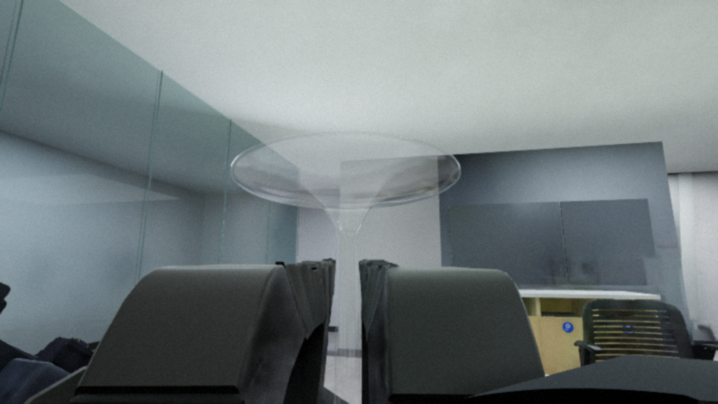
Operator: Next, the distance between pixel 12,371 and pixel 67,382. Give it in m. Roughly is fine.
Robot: 0.08
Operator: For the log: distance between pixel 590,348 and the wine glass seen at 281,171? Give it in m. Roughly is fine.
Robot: 1.88
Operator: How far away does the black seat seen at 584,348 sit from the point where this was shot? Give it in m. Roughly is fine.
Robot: 1.67
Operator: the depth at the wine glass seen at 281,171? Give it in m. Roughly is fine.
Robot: 0.11
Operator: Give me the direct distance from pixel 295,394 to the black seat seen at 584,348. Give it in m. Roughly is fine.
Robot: 2.01
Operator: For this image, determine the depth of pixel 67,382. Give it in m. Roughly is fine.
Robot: 0.12
